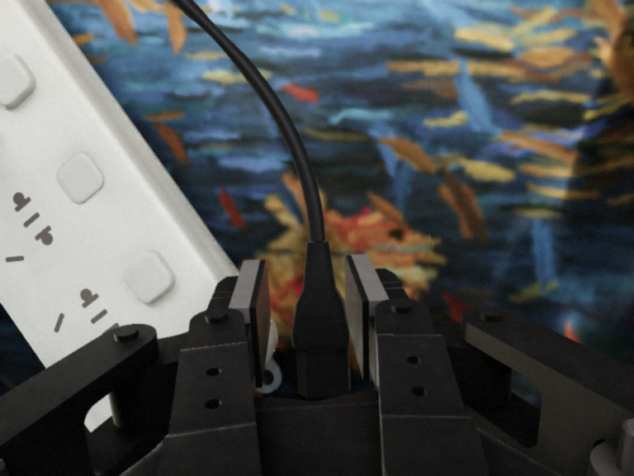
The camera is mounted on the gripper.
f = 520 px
How far is pixel [370, 373] to the black connector at pixel [319, 335], in cm? Just the number.
5.5

what depth is the black connector at pixel [319, 335] at
Report lengths in cm. Just the number.
18.4

Distance from pixel [366, 170] to the black power cable at pixel [311, 189], in cm? Just the number.
2.2

Depth to the black power cable at pixel [311, 189], please. Report lengths in cm. Just the number.
18.7

What's the distance to pixel [370, 373] from the camera position, in cm? Just the number.
13.0

Let me know the depth of pixel [14, 72]. Report lengths in cm. Just the number.
17.8

How far is pixel [310, 191] from where the picture was taken, in cm? Just the number.
18.7

Give me the depth of pixel [541, 20]. Report lengths in cm. Just the number.
17.9

